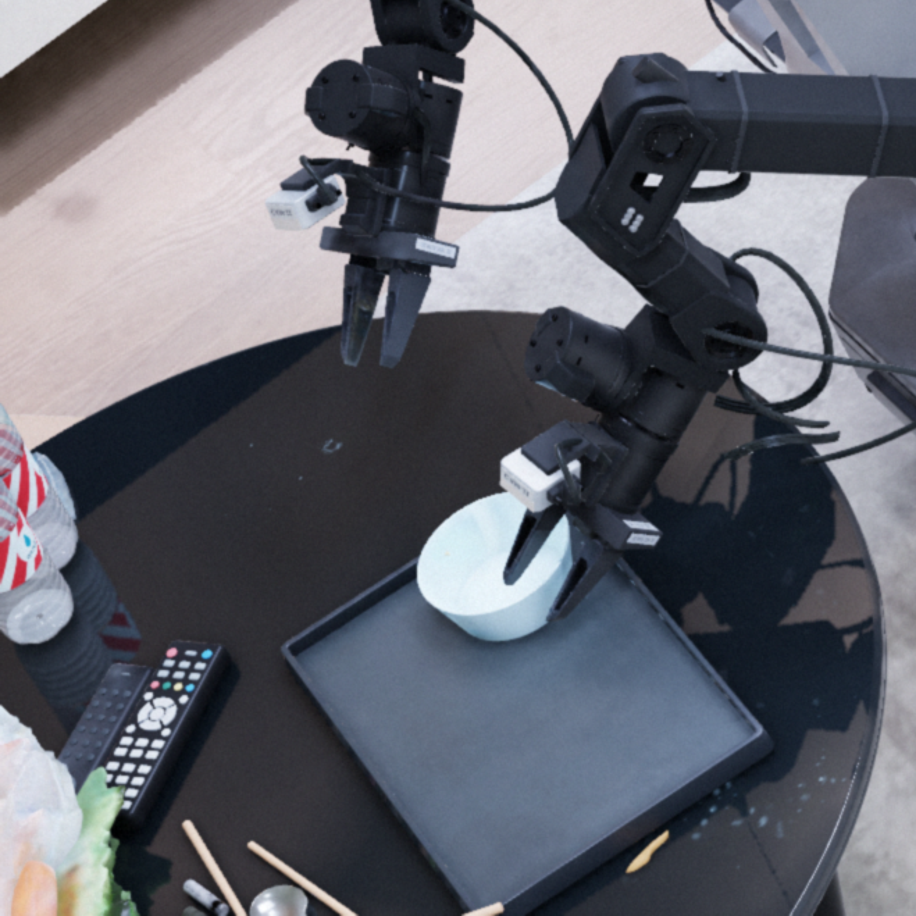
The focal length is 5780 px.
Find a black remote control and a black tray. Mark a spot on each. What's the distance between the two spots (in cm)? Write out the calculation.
Black remote control: at (142, 754), depth ≈ 417.7 cm
Black tray: at (608, 748), depth ≈ 403.8 cm
Difference across the image ≈ 33.9 cm
Depth difference = 417.7 - 403.8 = 13.9 cm
Straight-line distance = √(difference across the image² + depth difference²) = √(33.9² + 13.9²) = 36.6 cm
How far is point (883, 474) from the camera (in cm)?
475.1
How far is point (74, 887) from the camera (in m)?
4.07
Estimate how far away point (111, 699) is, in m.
4.23
